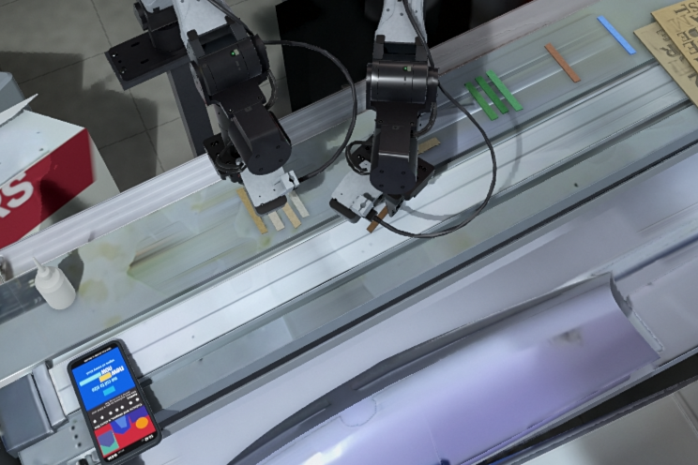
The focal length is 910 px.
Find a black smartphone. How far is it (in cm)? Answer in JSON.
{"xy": [119, 394], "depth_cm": 116.1}
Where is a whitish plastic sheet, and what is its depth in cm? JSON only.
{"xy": [451, 424], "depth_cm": 118.9}
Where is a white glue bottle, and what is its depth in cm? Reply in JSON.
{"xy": [58, 283], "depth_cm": 120.4}
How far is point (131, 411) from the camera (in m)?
1.144
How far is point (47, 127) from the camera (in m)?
1.940
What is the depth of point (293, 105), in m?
2.448
